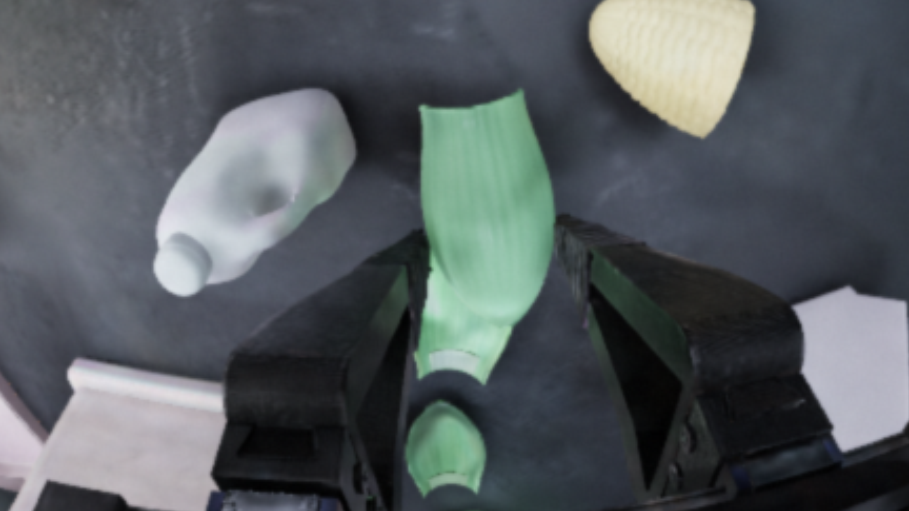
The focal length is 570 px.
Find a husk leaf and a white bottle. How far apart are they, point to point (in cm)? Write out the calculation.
Husk leaf: at (489, 247), depth ≈ 14.1 cm
White bottle: at (219, 230), depth ≈ 10.8 cm
Offset across the image ≈ 5.6 cm
Depth offset = 14.1 - 10.8 = 3.3 cm
Distance = √(offset across the image² + depth offset²) = √(5.6² + 3.3²) = 6.5 cm
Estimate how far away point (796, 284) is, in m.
0.202
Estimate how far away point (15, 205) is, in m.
0.169
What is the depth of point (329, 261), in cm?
18.5
